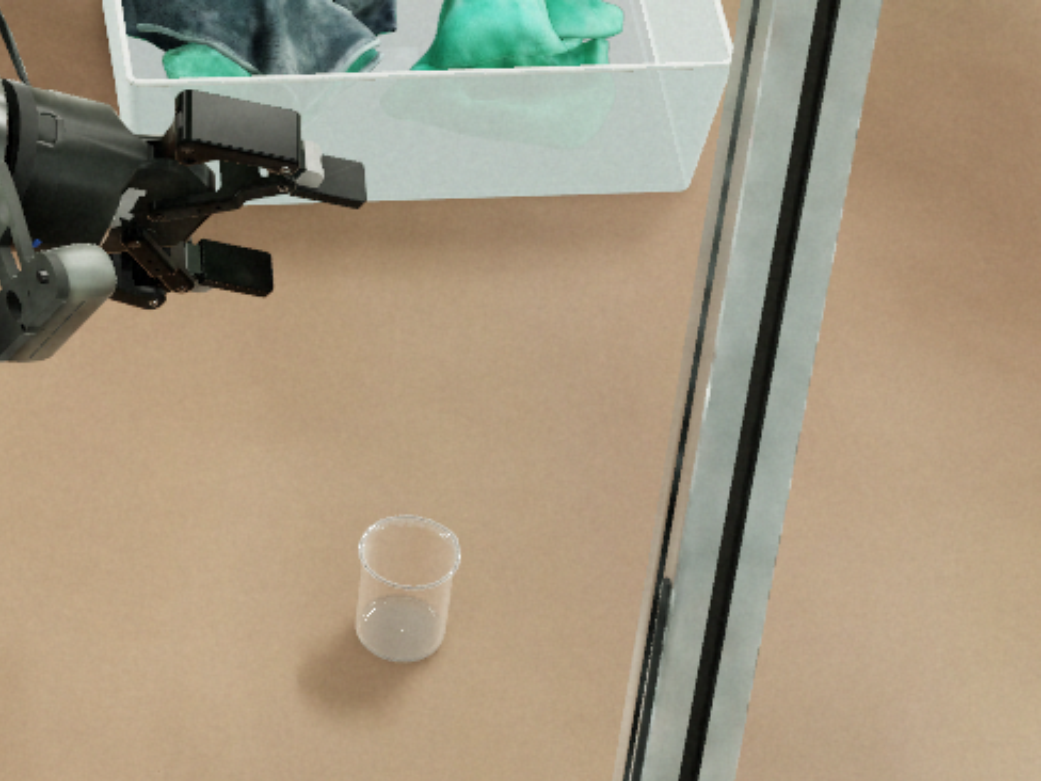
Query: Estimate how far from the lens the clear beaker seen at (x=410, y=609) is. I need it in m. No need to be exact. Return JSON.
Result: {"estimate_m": 2.5}
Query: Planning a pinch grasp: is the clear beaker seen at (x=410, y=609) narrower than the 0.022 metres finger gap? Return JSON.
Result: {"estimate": false}
